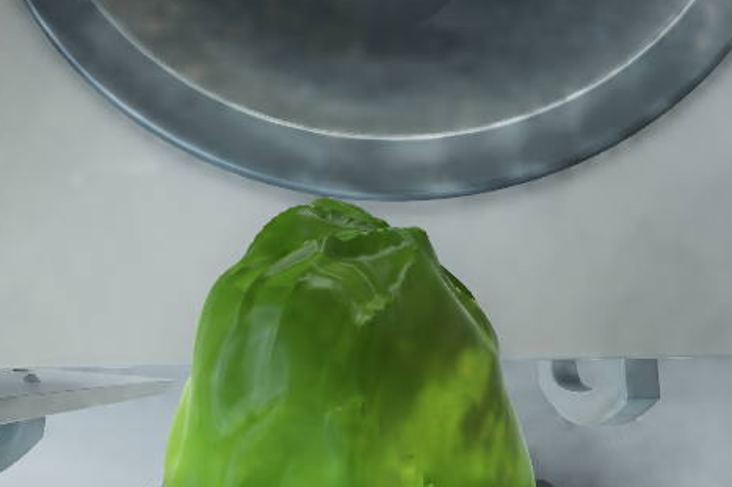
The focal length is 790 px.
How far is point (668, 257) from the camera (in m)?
0.139
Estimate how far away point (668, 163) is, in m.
0.143
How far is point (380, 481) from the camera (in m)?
0.070
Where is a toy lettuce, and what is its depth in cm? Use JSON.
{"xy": [273, 476], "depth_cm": 7.2}
